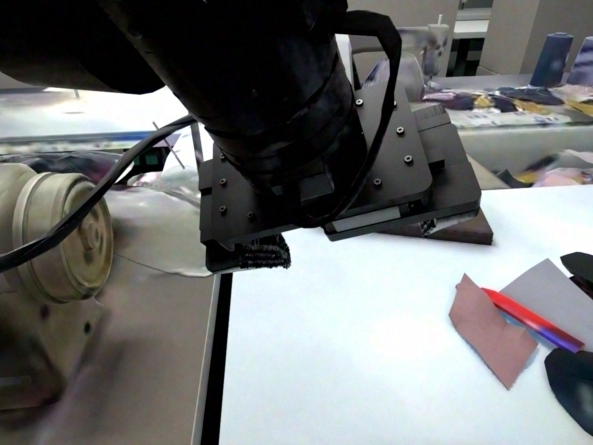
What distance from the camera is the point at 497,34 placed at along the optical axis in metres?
1.696

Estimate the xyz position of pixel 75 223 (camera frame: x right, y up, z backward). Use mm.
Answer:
(-95, 0, -168)

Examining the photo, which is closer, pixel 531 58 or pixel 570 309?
pixel 570 309

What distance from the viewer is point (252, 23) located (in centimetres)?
9.4

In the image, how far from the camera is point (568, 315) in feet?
1.408

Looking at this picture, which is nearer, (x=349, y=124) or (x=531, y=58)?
(x=349, y=124)

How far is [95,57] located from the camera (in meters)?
0.127

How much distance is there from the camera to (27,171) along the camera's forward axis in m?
0.354

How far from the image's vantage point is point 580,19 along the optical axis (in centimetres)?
147.6

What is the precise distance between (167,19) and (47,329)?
37.9cm

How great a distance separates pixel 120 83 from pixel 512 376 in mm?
428

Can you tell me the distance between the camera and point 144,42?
99mm

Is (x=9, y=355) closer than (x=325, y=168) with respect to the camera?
No

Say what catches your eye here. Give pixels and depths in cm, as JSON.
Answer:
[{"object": "pink offcut", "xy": [504, 357], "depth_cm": 40.4}, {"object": "machine", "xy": [416, 39], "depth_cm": 122.7}]

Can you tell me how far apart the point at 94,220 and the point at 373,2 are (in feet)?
4.464

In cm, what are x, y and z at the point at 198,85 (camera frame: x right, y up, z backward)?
(-2.7, 3.8, -10.7)

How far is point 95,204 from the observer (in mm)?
182
